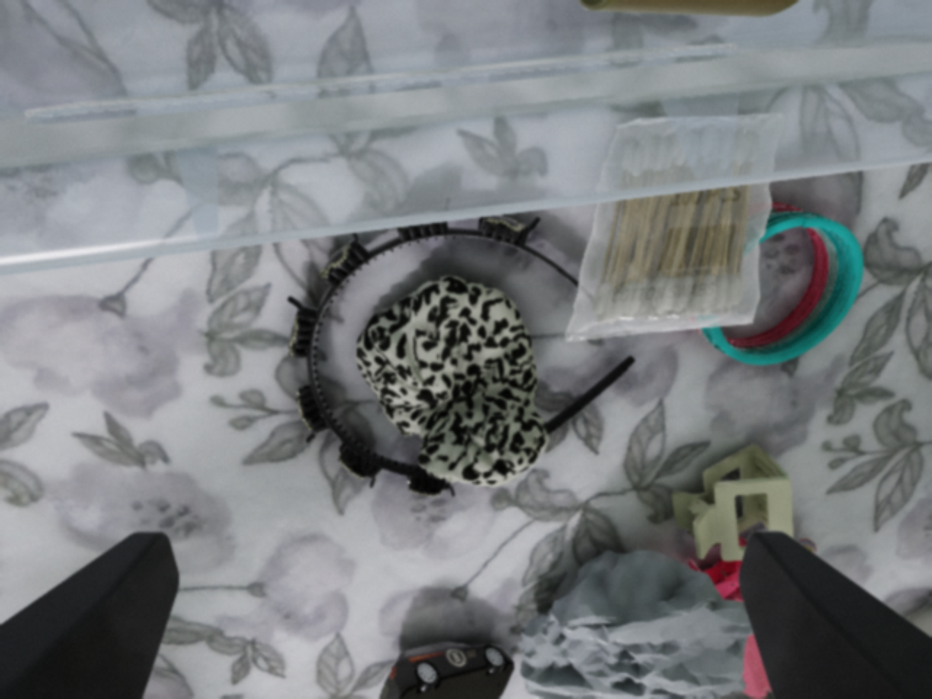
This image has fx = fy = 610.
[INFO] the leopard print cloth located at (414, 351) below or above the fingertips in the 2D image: above
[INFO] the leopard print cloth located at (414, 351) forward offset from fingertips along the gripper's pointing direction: 14 centimeters
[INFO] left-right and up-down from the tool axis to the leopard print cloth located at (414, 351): 2 centimeters to the left, 4 centimeters down
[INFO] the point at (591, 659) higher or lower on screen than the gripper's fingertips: lower
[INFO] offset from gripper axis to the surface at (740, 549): 14 centimeters to the right, 16 centimeters down
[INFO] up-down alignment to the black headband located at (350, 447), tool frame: 9 centimeters down
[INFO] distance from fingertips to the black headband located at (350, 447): 18 centimeters
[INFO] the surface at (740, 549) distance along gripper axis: 16 centimeters
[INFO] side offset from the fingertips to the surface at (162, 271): 12 centimeters to the left
